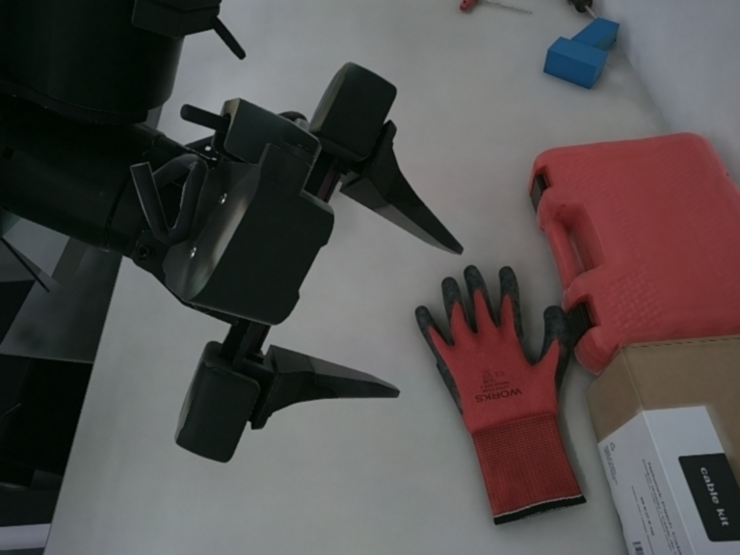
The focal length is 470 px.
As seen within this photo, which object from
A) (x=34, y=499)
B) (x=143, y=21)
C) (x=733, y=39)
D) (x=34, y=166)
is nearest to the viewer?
(x=143, y=21)

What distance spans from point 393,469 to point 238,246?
387 mm

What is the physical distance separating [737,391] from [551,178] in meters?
0.292

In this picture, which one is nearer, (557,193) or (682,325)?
(682,325)

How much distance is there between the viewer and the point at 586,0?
31.85 inches

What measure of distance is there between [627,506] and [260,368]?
36.7 cm

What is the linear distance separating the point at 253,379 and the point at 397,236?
0.427 meters

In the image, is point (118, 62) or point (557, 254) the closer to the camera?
point (118, 62)

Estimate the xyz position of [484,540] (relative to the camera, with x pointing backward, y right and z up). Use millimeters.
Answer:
(-428, 104, -240)

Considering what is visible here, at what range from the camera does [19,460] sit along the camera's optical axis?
733mm

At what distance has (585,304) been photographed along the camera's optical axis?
0.479 metres

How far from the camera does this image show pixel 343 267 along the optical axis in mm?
600

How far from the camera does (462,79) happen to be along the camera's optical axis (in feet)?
2.529

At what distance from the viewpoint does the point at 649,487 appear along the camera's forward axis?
364 millimetres

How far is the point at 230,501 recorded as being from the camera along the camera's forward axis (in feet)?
1.532

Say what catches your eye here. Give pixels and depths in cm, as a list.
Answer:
- blue block (578,66): 71.0 cm

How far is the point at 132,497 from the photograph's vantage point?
1.570 ft

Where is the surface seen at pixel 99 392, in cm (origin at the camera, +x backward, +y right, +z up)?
(-54.4, -31.4, -13.4)
